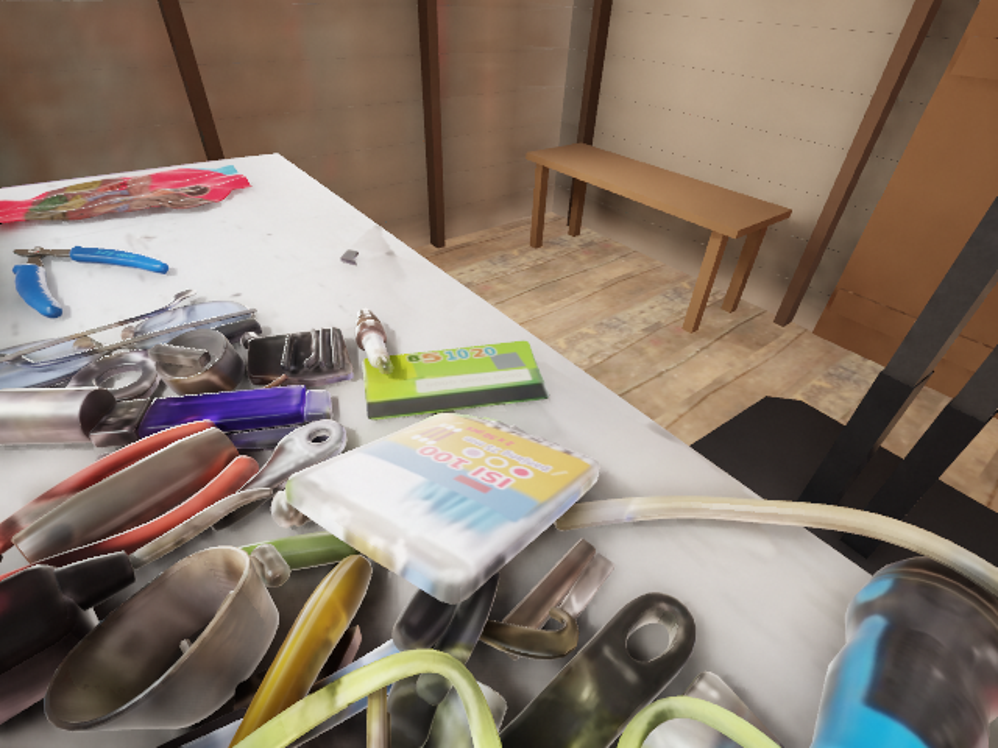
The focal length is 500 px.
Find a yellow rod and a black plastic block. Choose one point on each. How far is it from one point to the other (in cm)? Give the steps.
Yellow rod: pixel (322, 636), depth ≈ 13.2 cm
Black plastic block: pixel (309, 356), depth ≈ 26.0 cm
Difference across the image ≈ 9.5 cm
Depth difference = 26.0 - 13.2 = 12.8 cm
Total distance = sqrt(difference across the image^2 + depth difference^2) = sqrt(9.5^2 + 12.8^2) = 15.9 cm
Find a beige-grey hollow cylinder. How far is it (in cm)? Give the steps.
Location: (155, 667)
Edge pixels: (130, 595), (220, 707)
Apparent size = sqrt((220 - 130)^2 + (707 - 595)^2) = 144 px
True size ≈ 4.2 cm
Distance = focal length * true size / apparent size = 500 * 4.2 / 144 = 14.6 cm
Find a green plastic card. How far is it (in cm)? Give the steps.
Location: (417, 387)
Edge pixels: (365, 389), (539, 368)
Apparent size = sqrt((539 - 365)^2 + (389 - 368)^2) = 175 px
True size ≈ 9.1 cm
Distance = focal length * true size / apparent size = 500 * 9.1 / 175 = 26.0 cm
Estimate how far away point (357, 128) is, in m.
2.052
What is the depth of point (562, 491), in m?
0.171
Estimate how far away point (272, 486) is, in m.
0.195
